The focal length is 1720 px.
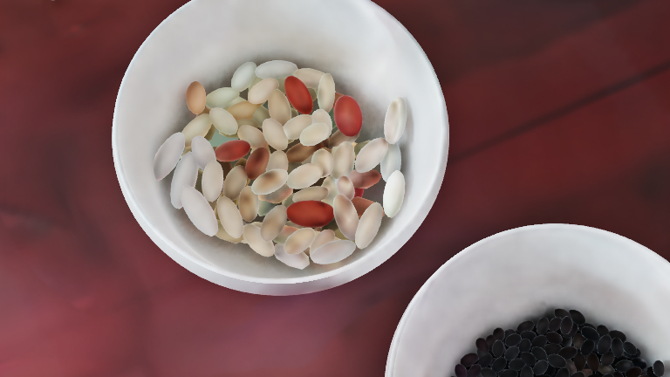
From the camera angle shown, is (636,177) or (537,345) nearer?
(537,345)

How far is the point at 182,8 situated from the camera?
62.9cm

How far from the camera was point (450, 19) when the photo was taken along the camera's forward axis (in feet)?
2.28

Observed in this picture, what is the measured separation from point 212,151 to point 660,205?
6.87 inches

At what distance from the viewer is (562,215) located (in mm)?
663

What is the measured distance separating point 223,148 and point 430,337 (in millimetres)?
107

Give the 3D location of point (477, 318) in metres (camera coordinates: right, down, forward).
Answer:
(0.052, 0.048, 0.629)

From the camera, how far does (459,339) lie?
2.060 feet

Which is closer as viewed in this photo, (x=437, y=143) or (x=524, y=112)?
(x=437, y=143)

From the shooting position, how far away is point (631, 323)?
24.69 inches

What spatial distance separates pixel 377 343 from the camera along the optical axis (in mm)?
645

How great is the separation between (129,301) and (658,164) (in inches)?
8.34

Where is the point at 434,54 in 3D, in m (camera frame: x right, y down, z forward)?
(0.040, -0.054, 0.689)

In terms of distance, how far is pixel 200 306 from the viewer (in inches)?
25.63

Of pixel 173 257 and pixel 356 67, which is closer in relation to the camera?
pixel 173 257

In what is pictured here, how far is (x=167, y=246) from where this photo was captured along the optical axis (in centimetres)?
59.9

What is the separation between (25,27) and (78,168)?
67 mm

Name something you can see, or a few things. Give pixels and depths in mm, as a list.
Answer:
- pale oval seed [183,178]: 640 mm
